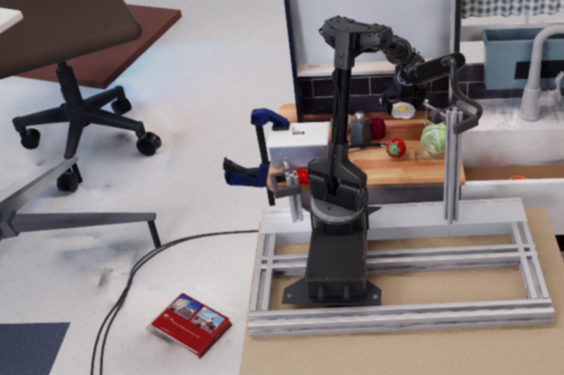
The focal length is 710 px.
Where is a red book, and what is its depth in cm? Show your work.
Position in the image: (191, 316)
Opposite edges: (179, 343), (204, 305)
Apparent size = sqrt((204 - 179)**2 + (343 - 305)**2) = 45 px
Actual size ~ 11.4 cm
Distance = focal length * actual size / apparent size = 710 * 11.4 / 45 = 179.9 cm
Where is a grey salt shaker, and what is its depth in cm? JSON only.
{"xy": [359, 125], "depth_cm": 146.6}
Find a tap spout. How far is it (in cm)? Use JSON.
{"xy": [536, 76], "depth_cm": 148.5}
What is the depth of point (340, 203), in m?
1.191
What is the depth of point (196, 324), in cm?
177.5
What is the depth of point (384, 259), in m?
1.218
